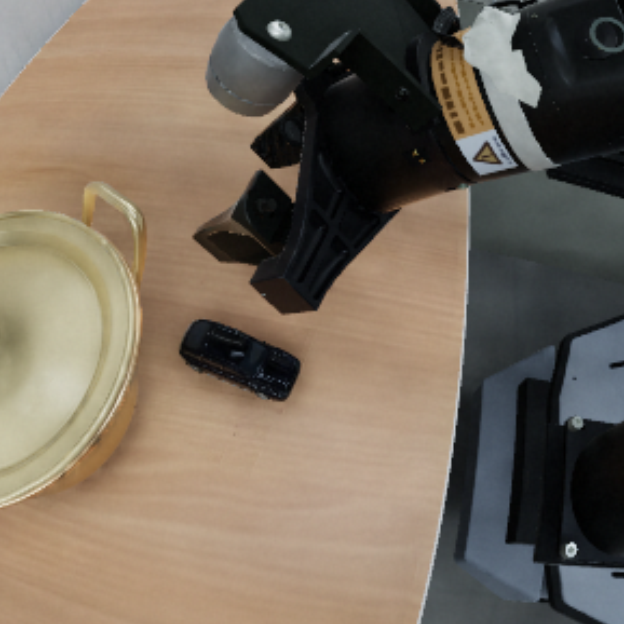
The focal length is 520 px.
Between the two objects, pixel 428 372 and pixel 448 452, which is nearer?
pixel 448 452

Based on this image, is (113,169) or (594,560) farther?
(113,169)

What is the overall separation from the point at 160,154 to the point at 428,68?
0.876 feet

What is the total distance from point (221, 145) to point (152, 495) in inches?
10.29

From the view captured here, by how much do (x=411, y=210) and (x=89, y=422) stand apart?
0.25 m

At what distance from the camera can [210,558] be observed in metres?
0.24

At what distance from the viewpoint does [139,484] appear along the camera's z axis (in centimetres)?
25.6

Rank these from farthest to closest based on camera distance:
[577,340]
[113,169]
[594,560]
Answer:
[577,340], [113,169], [594,560]

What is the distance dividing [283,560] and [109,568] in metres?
0.09

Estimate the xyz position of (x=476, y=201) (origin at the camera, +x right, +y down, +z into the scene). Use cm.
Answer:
(37.7, -24.9, 112.2)

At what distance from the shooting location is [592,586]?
0.61 metres

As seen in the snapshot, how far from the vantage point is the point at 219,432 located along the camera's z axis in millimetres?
272

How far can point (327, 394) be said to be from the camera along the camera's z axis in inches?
11.25

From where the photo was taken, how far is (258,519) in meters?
0.25

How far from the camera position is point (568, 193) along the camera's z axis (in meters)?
1.03

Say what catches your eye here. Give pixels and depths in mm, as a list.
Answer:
- black toy car (266, 363): 277 mm
- gold pot (102, 450): 240 mm

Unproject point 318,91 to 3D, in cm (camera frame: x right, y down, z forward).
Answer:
(0.5, -9.0, 20.0)

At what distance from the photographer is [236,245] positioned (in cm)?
24.5
